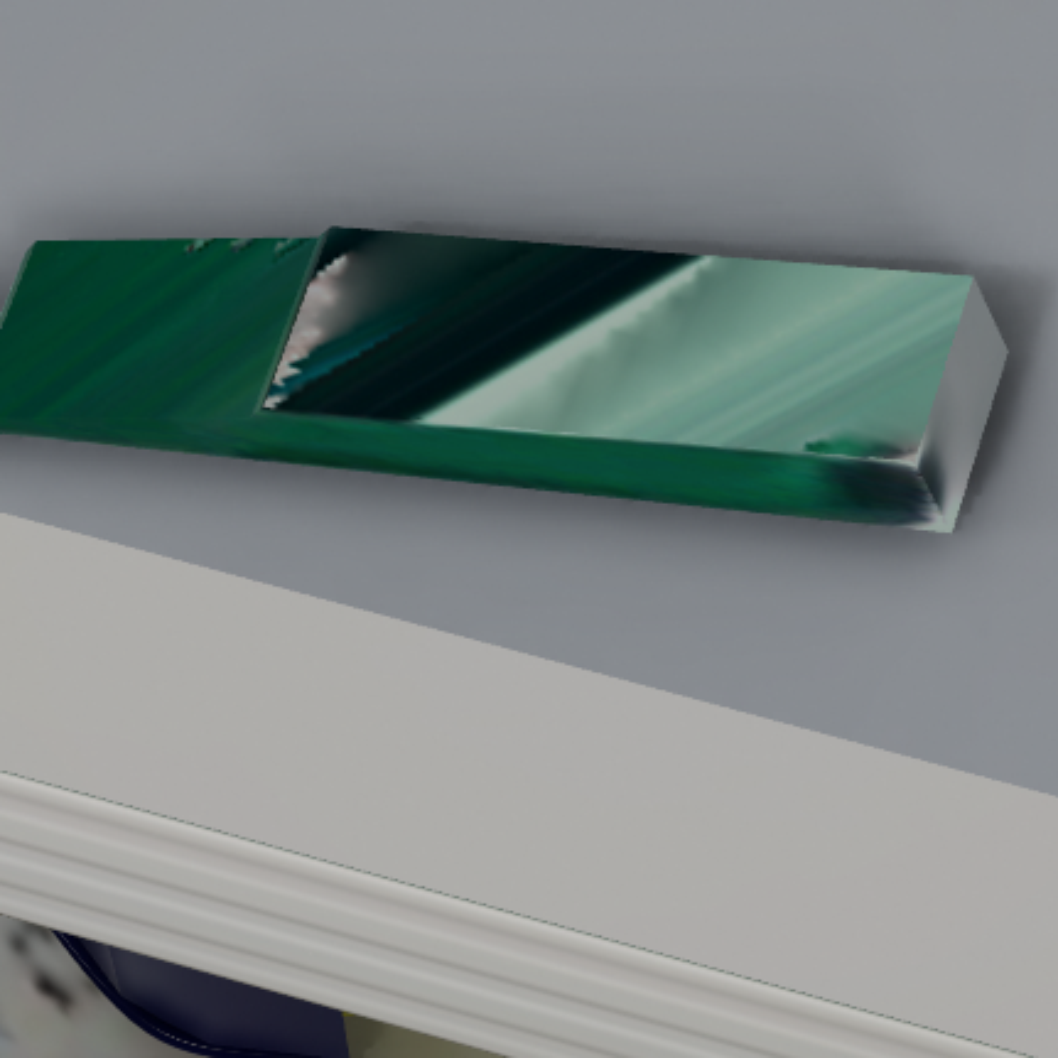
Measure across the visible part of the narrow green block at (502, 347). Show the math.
Actual size ≈ 2.4 cm
Edges: (488, 485), (514, 240)
Apparent size = √((514 - 488)² + (485 - 240)²) = 246 px
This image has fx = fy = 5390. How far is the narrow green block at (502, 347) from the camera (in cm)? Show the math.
Distance from the camera = focal length × actual size / apparent size = 5390 × 2.4 / 246 = 52.6 cm
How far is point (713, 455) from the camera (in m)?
0.510
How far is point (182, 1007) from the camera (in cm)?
98.9
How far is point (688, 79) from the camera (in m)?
0.541
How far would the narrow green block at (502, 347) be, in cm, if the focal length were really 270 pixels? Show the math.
Distance from the camera = focal length × actual size / apparent size = 270 × 2.4 / 246 = 2.6 cm
